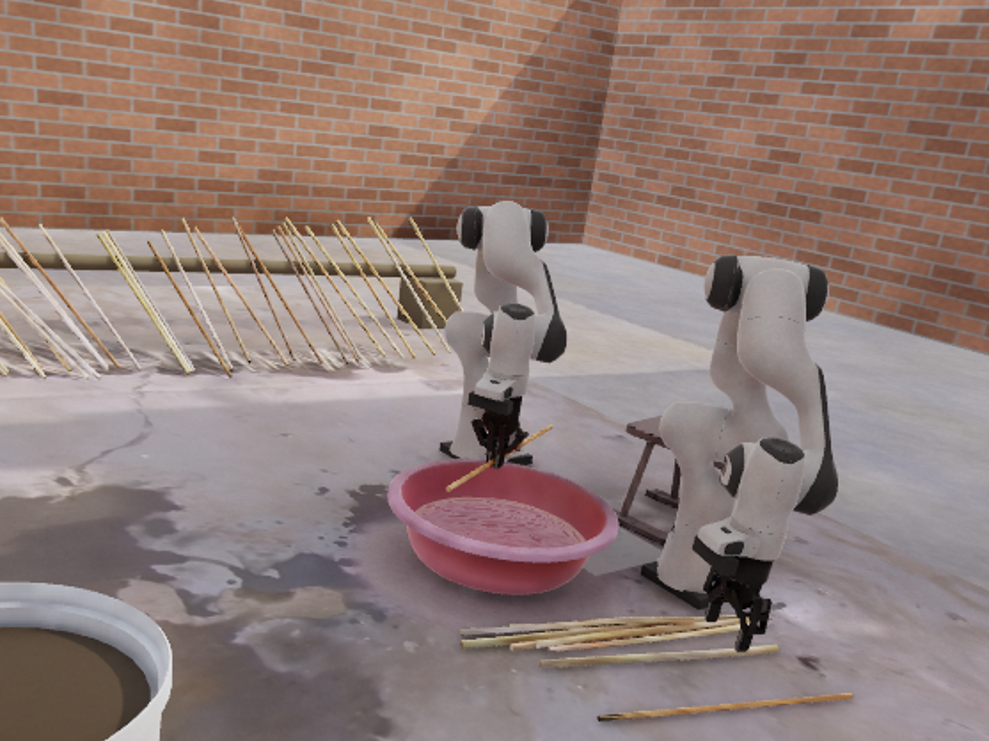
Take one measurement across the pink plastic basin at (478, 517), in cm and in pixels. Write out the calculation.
True size ~ 44.4 cm
Edges: (396, 516), (614, 540)
Size in the image = sqrt((614 - 396)**2 + (540 - 516)**2) = 219 px
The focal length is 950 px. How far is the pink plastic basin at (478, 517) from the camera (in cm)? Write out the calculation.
Depth = focal length * true size / size in the image = 950 * 44.4 / 219 = 192.6 cm
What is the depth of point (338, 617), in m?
1.773
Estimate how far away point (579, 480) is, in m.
2.600
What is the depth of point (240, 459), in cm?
245.0
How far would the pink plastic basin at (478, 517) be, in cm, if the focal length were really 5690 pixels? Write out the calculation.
Depth = focal length * true size / size in the image = 5690 * 44.4 / 219 = 1153.6 cm
